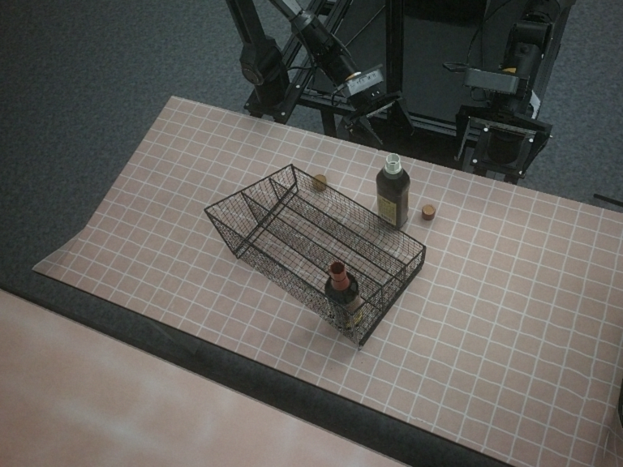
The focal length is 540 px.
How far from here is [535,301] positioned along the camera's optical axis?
1.089 m

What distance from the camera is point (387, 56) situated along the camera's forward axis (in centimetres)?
117.5

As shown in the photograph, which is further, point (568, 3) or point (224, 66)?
point (224, 66)

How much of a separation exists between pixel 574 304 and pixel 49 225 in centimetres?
200.4

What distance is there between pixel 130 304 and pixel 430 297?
0.653 meters

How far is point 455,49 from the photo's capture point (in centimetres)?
145.2

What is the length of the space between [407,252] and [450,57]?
599 mm

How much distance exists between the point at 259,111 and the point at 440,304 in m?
0.673

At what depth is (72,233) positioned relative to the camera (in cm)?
222.3

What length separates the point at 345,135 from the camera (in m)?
1.961

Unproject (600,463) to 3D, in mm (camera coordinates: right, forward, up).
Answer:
(504, 945, -401)

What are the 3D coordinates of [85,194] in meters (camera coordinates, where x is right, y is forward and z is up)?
(-0.962, 2.307, 0.168)

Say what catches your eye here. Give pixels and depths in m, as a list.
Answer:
- black wire rack [393,302]: 1.082 m
- dark seasoning bottle [395,210]: 1.116 m

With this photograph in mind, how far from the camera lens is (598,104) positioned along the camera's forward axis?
85.88 inches

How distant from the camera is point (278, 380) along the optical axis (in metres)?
1.835

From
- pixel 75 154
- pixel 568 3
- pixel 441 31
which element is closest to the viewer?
pixel 568 3

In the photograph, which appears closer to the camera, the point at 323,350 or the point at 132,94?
the point at 323,350

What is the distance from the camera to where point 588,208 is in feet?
3.825
